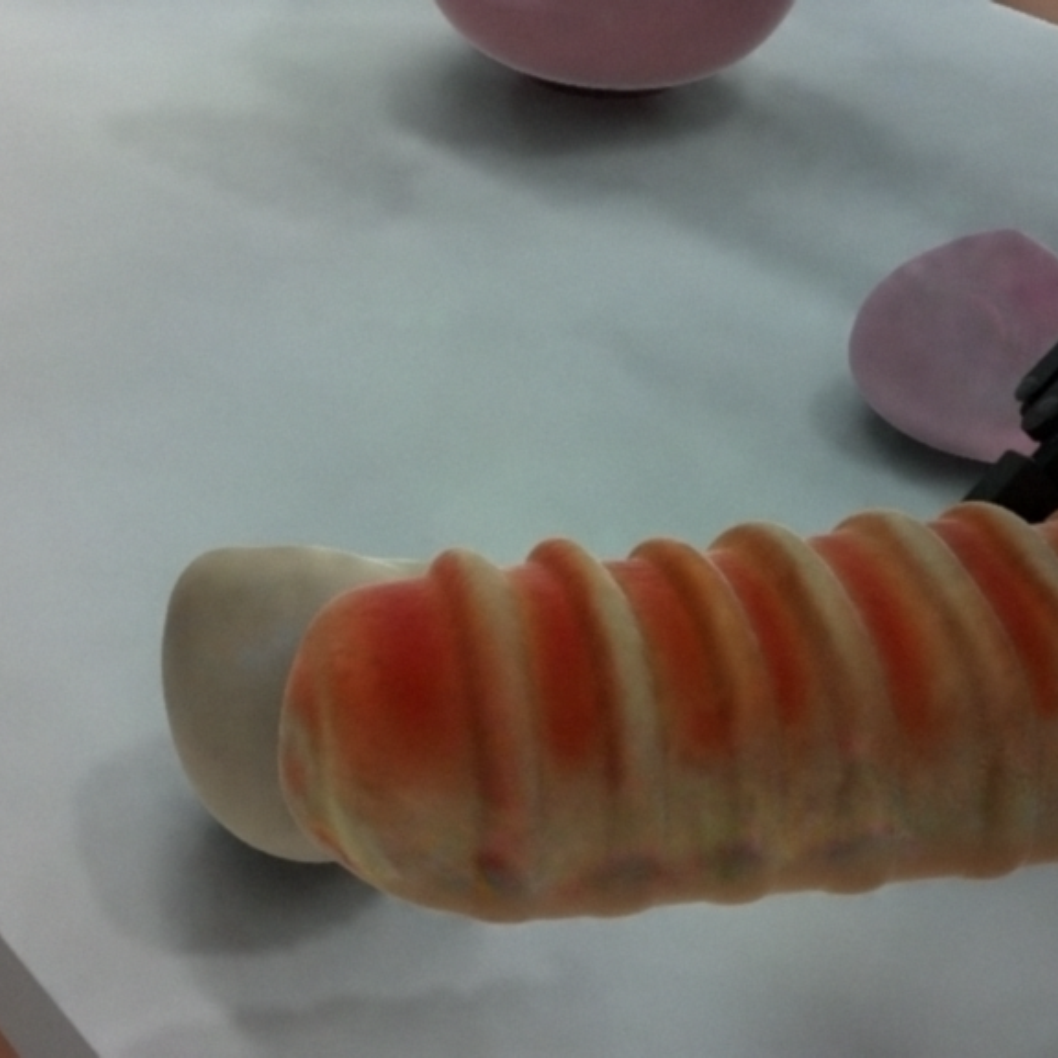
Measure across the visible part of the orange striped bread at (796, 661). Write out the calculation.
Real size ≈ 5.1 cm
Endpoints: (784, 527), (817, 890)
Apparent size = √((817 - 784)² + (890 - 527)²) = 364 px
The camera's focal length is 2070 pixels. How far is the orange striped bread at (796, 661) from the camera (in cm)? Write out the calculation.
Distance from the camera = focal length × real size / apparent size = 2070 × 5.1 / 364 = 29.0 cm
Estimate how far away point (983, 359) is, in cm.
48.8
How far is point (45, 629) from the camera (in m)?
0.42
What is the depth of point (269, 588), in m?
0.34
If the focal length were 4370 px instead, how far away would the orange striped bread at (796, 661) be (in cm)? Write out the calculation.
Distance from the camera = focal length × real size / apparent size = 4370 × 5.1 / 364 = 61.2 cm
